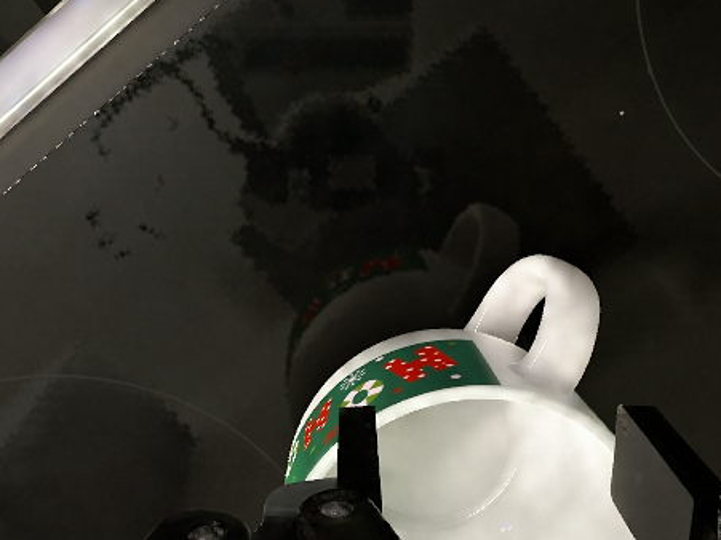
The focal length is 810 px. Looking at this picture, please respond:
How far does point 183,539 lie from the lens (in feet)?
0.37

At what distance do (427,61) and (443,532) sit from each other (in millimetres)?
192

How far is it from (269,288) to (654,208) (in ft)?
0.51

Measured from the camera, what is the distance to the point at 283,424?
1.103ft

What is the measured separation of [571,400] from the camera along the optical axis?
0.25 meters

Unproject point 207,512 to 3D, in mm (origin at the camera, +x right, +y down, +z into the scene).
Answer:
(-23, 36, 119)

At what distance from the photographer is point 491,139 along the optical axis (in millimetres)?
312

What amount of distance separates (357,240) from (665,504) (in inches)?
7.60

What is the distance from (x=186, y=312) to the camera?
0.32 m

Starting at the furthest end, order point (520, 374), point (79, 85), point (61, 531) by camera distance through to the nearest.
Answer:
point (61, 531) > point (79, 85) > point (520, 374)

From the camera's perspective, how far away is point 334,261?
320mm

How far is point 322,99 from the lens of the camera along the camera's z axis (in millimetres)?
303

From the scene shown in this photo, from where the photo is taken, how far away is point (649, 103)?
12.32 inches

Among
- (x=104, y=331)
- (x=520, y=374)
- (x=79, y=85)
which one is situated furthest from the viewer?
(x=104, y=331)

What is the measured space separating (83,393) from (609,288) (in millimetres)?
217

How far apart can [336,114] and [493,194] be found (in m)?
0.07

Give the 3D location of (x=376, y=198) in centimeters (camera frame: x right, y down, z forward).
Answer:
(0.6, -2.8, 31.5)

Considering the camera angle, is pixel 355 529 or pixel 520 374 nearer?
pixel 355 529

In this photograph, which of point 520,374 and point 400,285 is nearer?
point 520,374

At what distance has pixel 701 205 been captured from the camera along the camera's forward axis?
325mm

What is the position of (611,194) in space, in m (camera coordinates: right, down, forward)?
(0.099, -0.030, 0.321)

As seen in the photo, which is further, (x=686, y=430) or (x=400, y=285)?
(x=686, y=430)

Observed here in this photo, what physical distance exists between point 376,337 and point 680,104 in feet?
0.49
